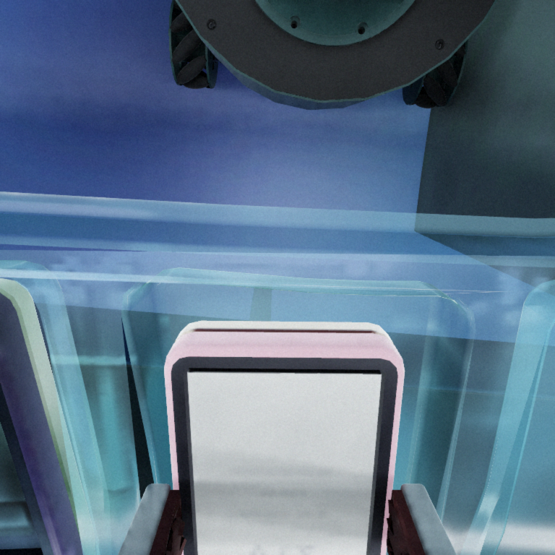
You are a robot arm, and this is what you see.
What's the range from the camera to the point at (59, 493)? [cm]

10.8 cm

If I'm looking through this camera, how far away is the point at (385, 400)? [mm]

92 mm

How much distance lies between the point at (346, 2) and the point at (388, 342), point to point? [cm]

52.1 cm

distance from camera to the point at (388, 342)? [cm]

9.3 cm

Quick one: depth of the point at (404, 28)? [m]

0.551 m

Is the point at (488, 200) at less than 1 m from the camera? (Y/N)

Y

